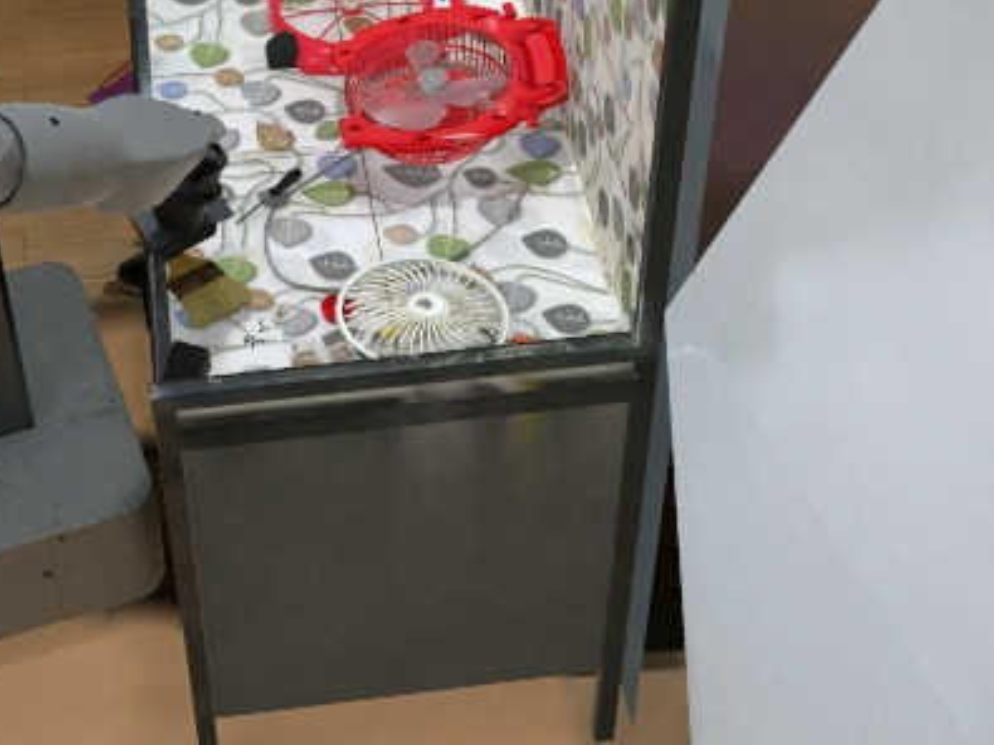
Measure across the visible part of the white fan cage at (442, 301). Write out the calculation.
Real span: about 19.2 cm
Edges: (335, 313), (502, 295)
Apparent span = sqrt((502 - 335)^2 + (313 - 295)^2) = 168 px
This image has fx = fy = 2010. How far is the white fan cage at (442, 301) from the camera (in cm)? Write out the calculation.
Depth = focal length * real span / apparent span = 2010 * 19.2 / 168 = 229.7 cm
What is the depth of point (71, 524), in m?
2.608
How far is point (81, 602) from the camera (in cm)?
271.1
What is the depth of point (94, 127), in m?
1.896
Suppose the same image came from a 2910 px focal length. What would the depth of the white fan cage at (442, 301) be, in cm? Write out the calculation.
Depth = focal length * real span / apparent span = 2910 * 19.2 / 168 = 332.6 cm
